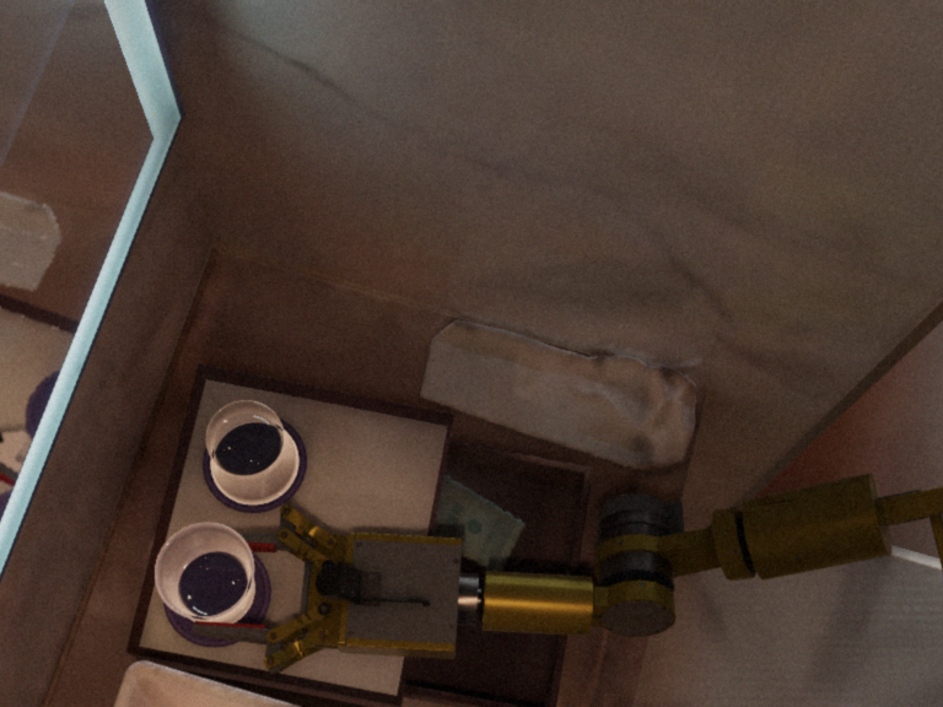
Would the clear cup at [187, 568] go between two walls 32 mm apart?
No
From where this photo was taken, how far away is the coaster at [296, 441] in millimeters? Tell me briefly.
Around 1215 mm.
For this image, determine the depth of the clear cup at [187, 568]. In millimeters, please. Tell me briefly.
Around 1135 mm.
